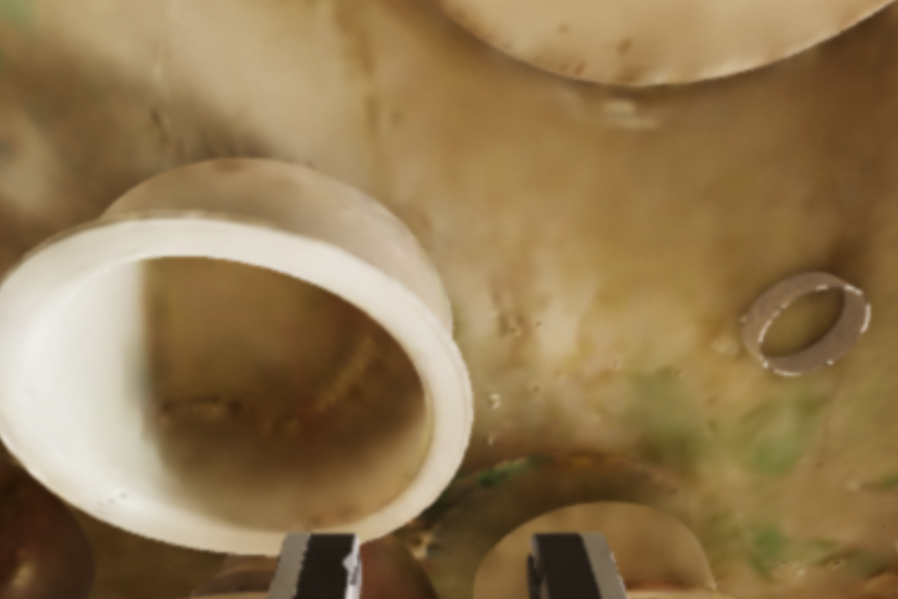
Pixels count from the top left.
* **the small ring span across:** 0.05 m.
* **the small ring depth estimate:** 0.21 m.
